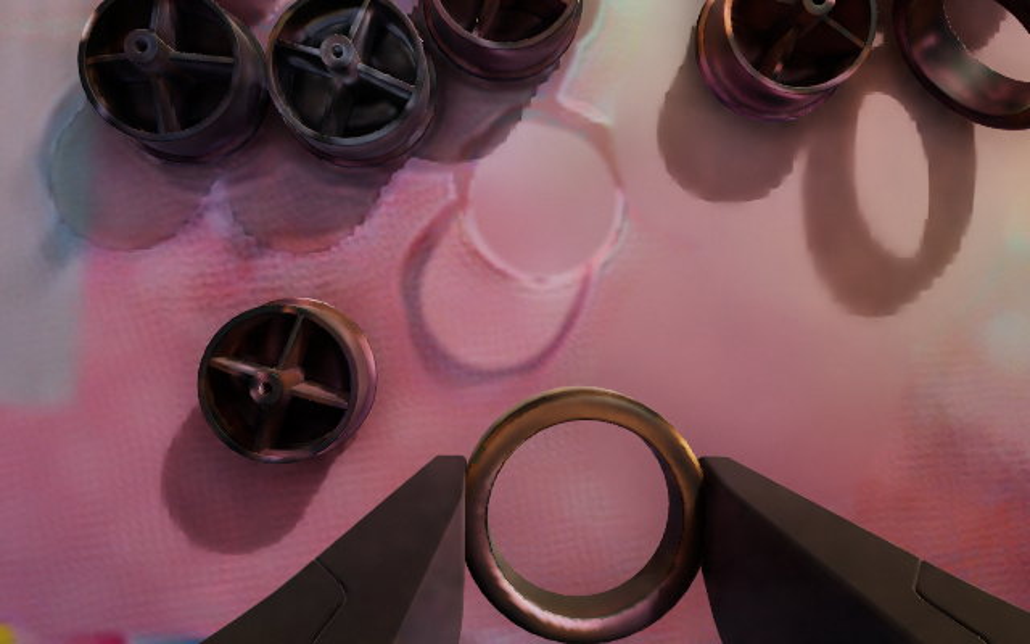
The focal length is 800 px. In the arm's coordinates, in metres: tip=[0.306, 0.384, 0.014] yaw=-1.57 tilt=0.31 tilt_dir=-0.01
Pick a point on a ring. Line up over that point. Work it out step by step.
Ring: at (935, 58)
Where the gripper would land: (544, 448)
Error right in the image ≈ 0.068 m
Error up in the image ≈ 0.071 m
Image right, in the arm's axes = (cos(yaw), sin(yaw)) = (cos(-1.57), sin(-1.57)) = (0.001, -1.000)
Image up, in the arm's axes = (-sin(yaw), cos(yaw)) = (1.000, 0.001)
Move = error right * image right + error up * image up = 0.068 * (0.001, -1.000) + 0.071 * (1.000, 0.001) = (0.071, -0.068) m
New position = tip + move = (0.306, 0.384) + (0.071, -0.068) = (0.377, 0.316) m
Distance to move = sqrt(0.071^2 + (-0.068)^2) = 0.098 m
Lined up to begin with (within 0.02 m)? 0.098 >= 0.02, so no
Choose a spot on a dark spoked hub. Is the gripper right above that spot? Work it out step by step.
Dark spoked hub: at (372, 81)
Where the gripper would land: (544, 448)
Error right in the image ≈ -0.030 m
Error up in the image ≈ 0.062 m
Image right, in the arm's axes = (cos(yaw), sin(yaw)) = (cos(-1.57), sin(-1.57)) = (0.001, -1.000)
Image up, in the arm's axes = (-sin(yaw), cos(yaw)) = (1.000, 0.001)
Move = error right * image right + error up * image up = -0.030 * (0.001, -1.000) + 0.062 * (1.000, 0.001) = (0.062, 0.030) m
New position = tip + move = (0.306, 0.384) + (0.062, 0.030) = (0.368, 0.414) m
Distance to move = sqrt(0.062^2 + 0.030^2) = 0.069 m
Lined up (within 0.02 m)? 0.069 >= 0.02, so no
